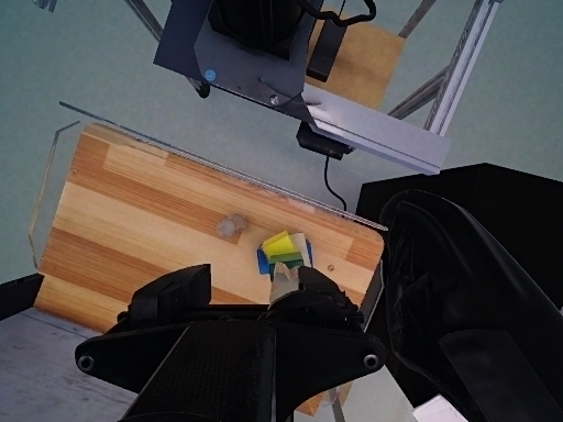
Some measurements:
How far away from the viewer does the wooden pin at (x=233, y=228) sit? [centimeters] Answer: Roughly 23.2 centimeters from the viewpoint.
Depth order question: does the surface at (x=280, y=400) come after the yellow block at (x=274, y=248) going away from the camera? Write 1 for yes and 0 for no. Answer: 0
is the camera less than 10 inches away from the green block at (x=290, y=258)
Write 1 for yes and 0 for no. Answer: 1
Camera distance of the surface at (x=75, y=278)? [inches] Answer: I'd estimate 11.5 inches.
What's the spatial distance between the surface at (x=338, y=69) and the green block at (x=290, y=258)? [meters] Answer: Estimated: 0.624 meters.
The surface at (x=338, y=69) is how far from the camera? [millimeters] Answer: Looks like 632 millimeters.
